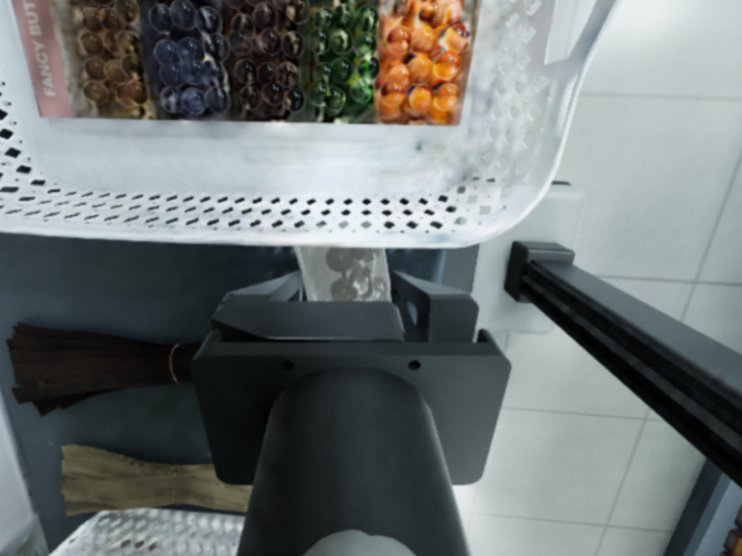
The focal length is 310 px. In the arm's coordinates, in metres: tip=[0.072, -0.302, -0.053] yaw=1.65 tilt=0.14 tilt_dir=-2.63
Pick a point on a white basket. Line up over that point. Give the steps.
White basket: pixel (244, 157)
Where the gripper would land: (348, 264)
Error right in the image ≈ -0.069 m
Error up in the image ≈ 0.078 m
Image right, in the arm's axes = (cos(yaw), sin(yaw)) = (cos(1.65), sin(1.65)) = (-0.079, 0.997)
Image up, in the arm's axes = (-sin(yaw), cos(yaw)) = (-0.997, -0.079)
Move = error right × image right + error up × image up = -0.069 × (-0.079, 0.997) + 0.078 × (-0.997, -0.079) = (-0.072, -0.075) m
Target = tip + move = (0.072, -0.302) + (-0.072, -0.075) = (0.000, -0.377) m
Distance to move = √((-0.072)² + (-0.075)²) = 0.104 m
Lined up before the move (within 0.02 m)? 0.104 ≥ 0.02, so no
